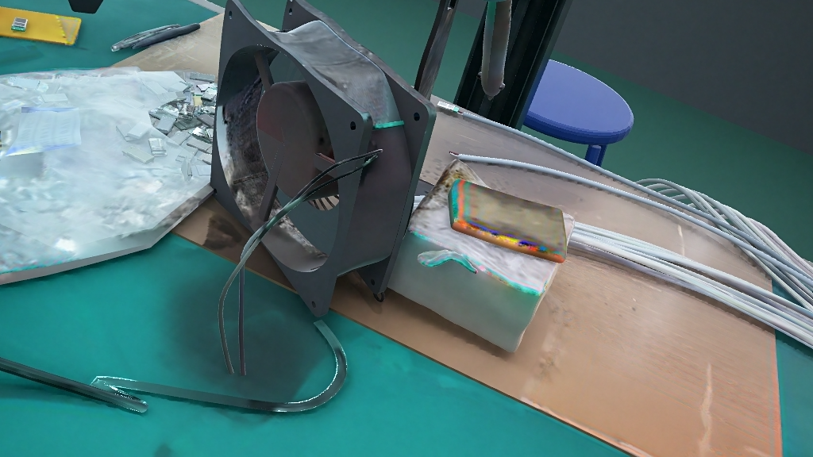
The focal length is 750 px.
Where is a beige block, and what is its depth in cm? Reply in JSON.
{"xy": [463, 282], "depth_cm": 36.5}
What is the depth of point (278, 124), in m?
0.36
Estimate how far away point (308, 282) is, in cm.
36.5
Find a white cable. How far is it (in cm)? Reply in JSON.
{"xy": [592, 184], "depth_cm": 55.2}
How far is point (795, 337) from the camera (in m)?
0.46
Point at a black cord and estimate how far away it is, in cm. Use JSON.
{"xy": [103, 393], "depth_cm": 30.3}
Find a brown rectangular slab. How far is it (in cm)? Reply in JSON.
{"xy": [494, 208], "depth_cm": 38.3}
